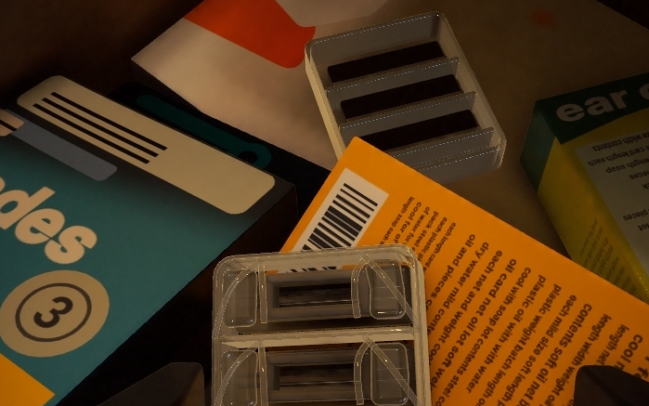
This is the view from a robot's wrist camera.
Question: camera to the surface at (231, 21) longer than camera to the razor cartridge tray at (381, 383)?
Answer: yes

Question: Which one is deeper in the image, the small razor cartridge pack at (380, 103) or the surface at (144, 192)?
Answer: the small razor cartridge pack at (380, 103)

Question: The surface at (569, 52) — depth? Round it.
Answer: 25 cm

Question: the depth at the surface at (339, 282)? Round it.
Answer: 16 cm

